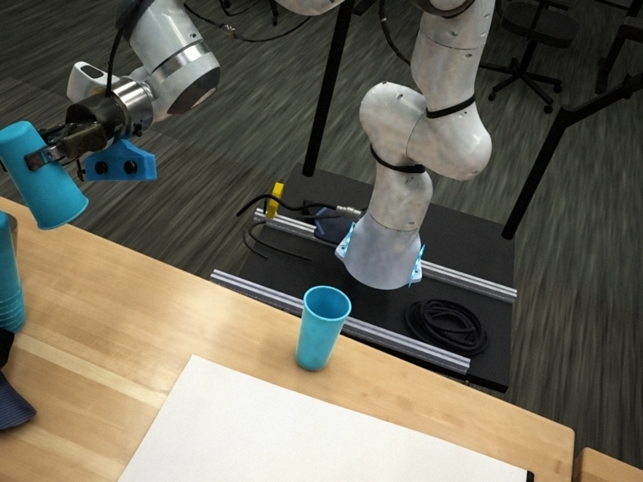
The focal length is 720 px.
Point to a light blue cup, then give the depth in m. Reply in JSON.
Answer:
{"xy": [317, 350], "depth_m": 1.156}

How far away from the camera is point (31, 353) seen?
1.109 meters

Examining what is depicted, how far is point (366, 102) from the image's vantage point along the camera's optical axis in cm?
129.0

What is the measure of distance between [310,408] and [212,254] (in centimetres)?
184.2

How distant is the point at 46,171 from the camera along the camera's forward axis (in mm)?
947

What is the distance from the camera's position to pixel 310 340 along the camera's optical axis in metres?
1.145

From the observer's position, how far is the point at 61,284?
4.037 feet

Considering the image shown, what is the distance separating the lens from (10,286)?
107.4 cm

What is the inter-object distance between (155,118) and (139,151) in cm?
7.0

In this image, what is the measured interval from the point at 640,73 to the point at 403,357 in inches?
29.02

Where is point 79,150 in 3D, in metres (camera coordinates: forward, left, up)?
(0.954, 0.320, 0.120)

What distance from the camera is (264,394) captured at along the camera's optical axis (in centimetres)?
113.7

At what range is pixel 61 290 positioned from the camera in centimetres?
122.0

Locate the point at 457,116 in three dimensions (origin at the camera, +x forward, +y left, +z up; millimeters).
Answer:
(1199, -226, 208)

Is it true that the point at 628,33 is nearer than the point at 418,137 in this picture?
No

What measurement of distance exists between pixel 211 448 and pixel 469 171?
24.40 inches

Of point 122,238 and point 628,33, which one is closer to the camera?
point 628,33

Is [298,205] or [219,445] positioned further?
[298,205]
